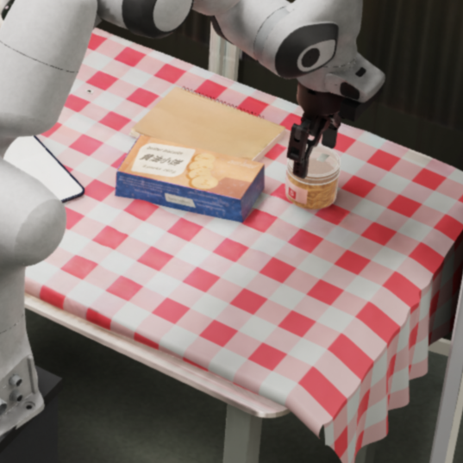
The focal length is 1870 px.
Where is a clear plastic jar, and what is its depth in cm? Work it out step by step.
Pixel: (328, 196)
Opposite edges: (285, 188), (336, 194)
Size in the image = √((336 - 285)² + (194 - 188)²) = 51 px
True size ≈ 7.9 cm
Depth = focal length × true size / size in the image = 1870 × 7.9 / 51 = 289.7 cm
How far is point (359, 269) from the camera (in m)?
2.80
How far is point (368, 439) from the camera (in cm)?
279.4
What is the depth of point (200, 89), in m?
3.14
